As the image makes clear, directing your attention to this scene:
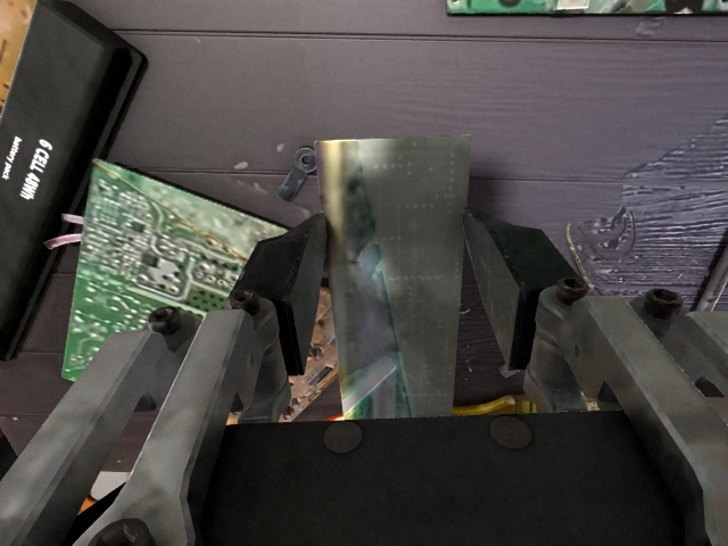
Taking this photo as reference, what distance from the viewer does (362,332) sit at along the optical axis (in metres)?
0.159

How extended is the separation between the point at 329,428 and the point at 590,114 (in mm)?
205

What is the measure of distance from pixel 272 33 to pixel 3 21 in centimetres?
11.5

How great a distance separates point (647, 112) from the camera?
0.650 feet

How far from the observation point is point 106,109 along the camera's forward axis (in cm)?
19.7

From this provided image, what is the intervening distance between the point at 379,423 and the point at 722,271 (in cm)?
25.5

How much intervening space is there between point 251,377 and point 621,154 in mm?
214

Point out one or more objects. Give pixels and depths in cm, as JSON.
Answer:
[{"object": "flat rectangular plate", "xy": [369, 190], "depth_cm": 13.1}]

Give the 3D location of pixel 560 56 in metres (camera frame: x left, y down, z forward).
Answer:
(-0.086, -0.095, 0.188)

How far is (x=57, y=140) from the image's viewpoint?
0.621 ft

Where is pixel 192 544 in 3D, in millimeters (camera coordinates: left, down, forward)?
(14, 23, 36)

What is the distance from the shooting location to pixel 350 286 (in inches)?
5.85

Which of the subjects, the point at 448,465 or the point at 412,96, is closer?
the point at 448,465

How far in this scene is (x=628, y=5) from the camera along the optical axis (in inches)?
6.87

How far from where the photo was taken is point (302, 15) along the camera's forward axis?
18.3 cm

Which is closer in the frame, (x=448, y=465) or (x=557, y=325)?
(x=448, y=465)

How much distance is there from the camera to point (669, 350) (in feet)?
0.206

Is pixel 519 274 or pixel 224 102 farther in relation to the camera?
pixel 224 102
